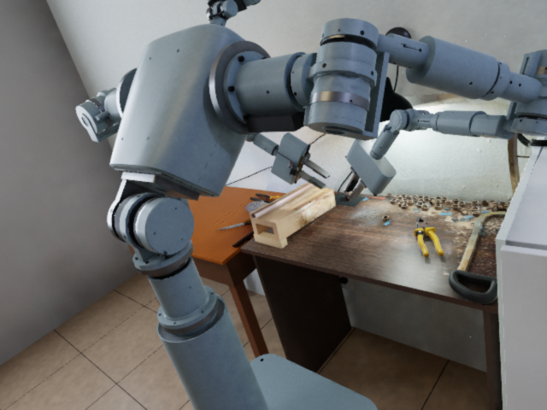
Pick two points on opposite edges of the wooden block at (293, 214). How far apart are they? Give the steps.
True size ≈ 33.1 cm
Edges: (253, 236), (334, 194)
Size in pixels = √((334 − 253)² + (236 − 194)²) = 91 px
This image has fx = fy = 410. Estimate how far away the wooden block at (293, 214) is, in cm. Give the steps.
Distance = focal length × true size ÷ size in pixels = 410 × 33.1 ÷ 91 = 149.1 cm
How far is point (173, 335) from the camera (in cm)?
90.3
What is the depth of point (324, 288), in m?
1.763
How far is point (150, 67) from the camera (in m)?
0.835
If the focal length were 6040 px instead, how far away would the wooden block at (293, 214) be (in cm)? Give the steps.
Distance = focal length × true size ÷ size in pixels = 6040 × 33.1 ÷ 91 = 2197.0 cm
